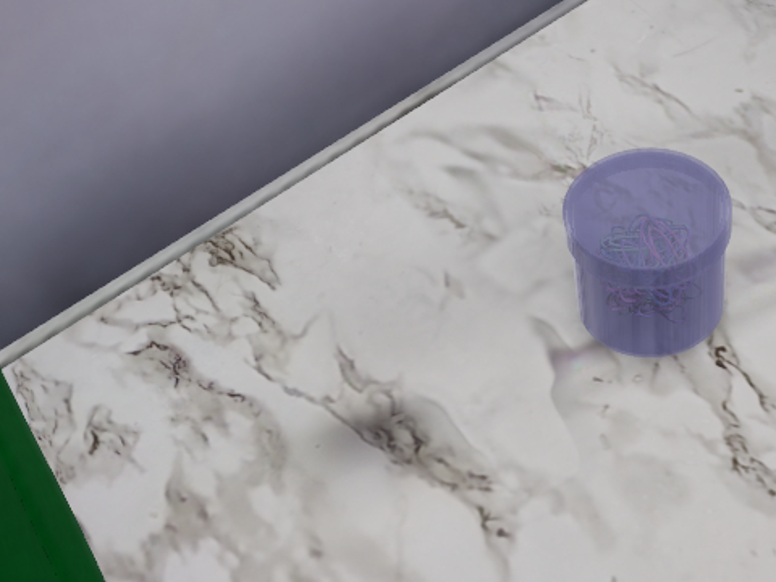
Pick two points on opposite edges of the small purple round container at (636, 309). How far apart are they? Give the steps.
True span ≈ 5.1 cm
Opposite edges: (577, 308), (724, 302)
Apparent span = √((724 − 577)² + (308 − 302)²) = 147 px
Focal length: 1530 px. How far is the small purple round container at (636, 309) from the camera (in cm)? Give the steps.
Depth = focal length × true span ÷ apparent span = 1530 × 5.1 ÷ 147 = 53.1 cm
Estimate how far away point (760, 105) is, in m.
0.614
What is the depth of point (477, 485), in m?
0.513
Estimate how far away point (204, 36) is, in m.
0.610
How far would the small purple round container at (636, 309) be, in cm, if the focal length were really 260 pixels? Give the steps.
Depth = focal length × true span ÷ apparent span = 260 × 5.1 ÷ 147 = 9.0 cm
